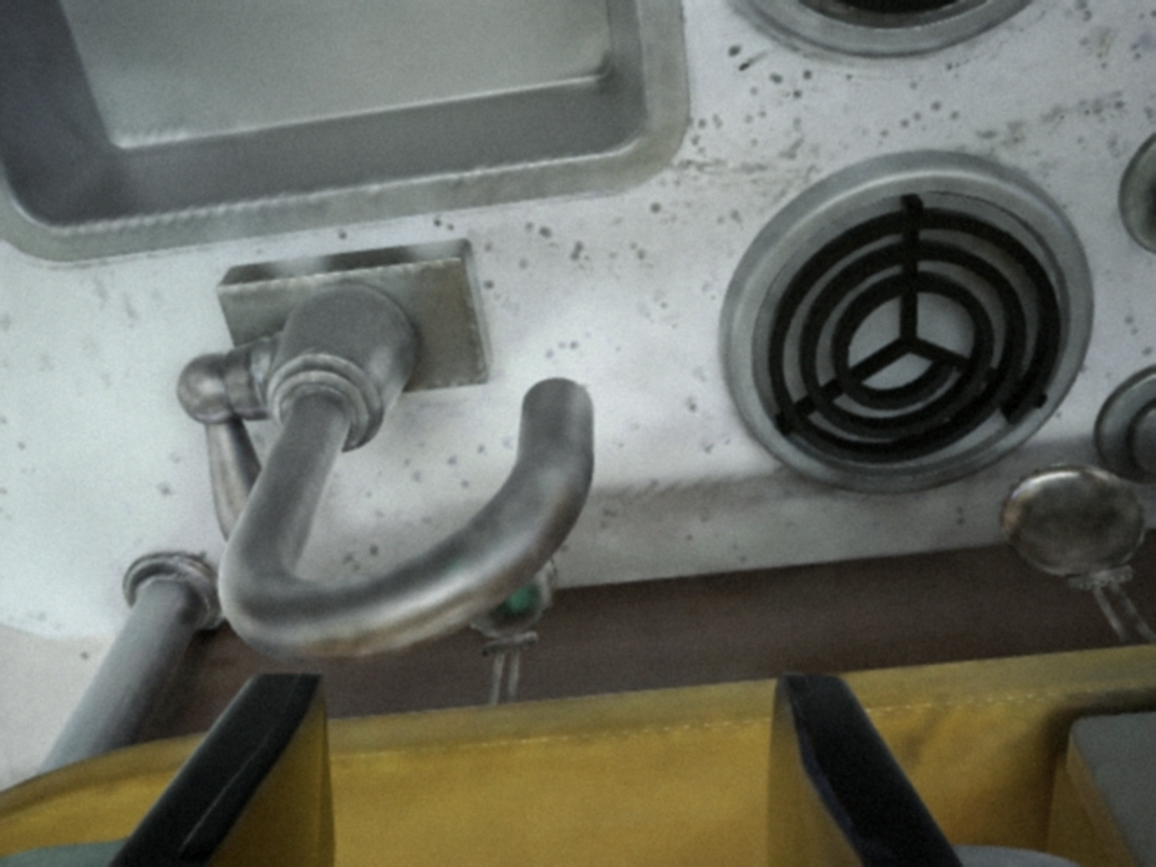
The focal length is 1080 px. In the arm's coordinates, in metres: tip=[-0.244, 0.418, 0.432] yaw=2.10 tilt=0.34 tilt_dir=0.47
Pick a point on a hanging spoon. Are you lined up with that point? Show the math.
Hanging spoon: at (1062, 539)
Spot straight below the gripper: (589, 55)
Error right in the picture ~ 0.160 m
Error up in the picture ~ -0.131 m
Picture right, in the arm's axes = (cos(yaw), sin(yaw)) = (cos(2.10), sin(2.10)) = (-0.505, 0.863)
Picture up, in the arm's axes = (-sin(yaw), cos(yaw)) = (-0.863, -0.505)
Move = error right * picture right + error up * picture up = 0.160 * (-0.505, 0.863) + (-0.131) * (-0.863, -0.505) = (0.032, 0.204) m
New position = tip + move = (-0.244, 0.418) + (0.032, 0.204) = (-0.212, 0.622) m
Length of the move = sqrt(0.032**2 + 0.204**2) = 0.206 m
Lined up (within 0.02 m)? 0.206 >= 0.02, so no
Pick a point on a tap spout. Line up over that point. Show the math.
Tap spout: at (430, 602)
Spot straight below the gripper: (589, 55)
Error right in the picture ~ -0.031 m
Error up in the picture ~ -0.064 m
Picture right, in the arm's axes = (cos(yaw), sin(yaw)) = (cos(2.10), sin(2.10)) = (-0.505, 0.863)
Picture up, in the arm's axes = (-sin(yaw), cos(yaw)) = (-0.863, -0.505)
Move = error right * picture right + error up * picture up = -0.031 * (-0.505, 0.863) + (-0.064) * (-0.863, -0.505) = (0.071, 0.006) m
New position = tip + move = (-0.244, 0.418) + (0.071, 0.006) = (-0.173, 0.424) m
Length of the move = sqrt(0.071**2 + 0.006**2) = 0.071 m
Lined up to begin with (within 0.02 m)? 0.071 >= 0.02, so no
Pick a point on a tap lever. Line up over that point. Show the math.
Tap lever: at (208, 391)
Spot straight below the gripper: (589, 55)
Error right in the picture ~ -0.126 m
Error up in the picture ~ -0.086 m
Picture right, in the arm's axes = (cos(yaw), sin(yaw)) = (cos(2.10), sin(2.10)) = (-0.505, 0.863)
Picture up, in the arm's axes = (-sin(yaw), cos(yaw)) = (-0.863, -0.505)
Move = error right * picture right + error up * picture up = -0.126 * (-0.505, 0.863) + (-0.086) * (-0.863, -0.505) = (0.138, -0.065) m
New position = tip + move = (-0.244, 0.418) + (0.138, -0.065) = (-0.106, 0.353) m
Length of the move = sqrt(0.138**2 + (-0.065)**2) = 0.153 m
Lined up to begin with (within 0.02 m)? 0.153 >= 0.02, so no
